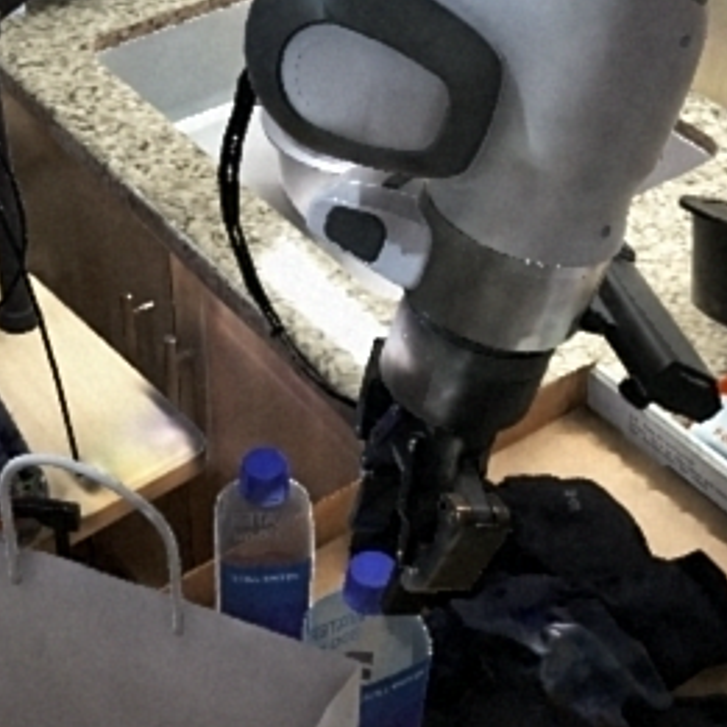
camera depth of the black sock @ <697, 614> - 99cm.
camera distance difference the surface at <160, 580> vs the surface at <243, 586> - 100cm.
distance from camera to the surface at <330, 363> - 123cm.
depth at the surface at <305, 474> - 141cm.
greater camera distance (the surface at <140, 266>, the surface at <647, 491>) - The surface at <140, 266>.
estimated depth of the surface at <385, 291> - 153cm.
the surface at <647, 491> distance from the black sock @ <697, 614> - 15cm.
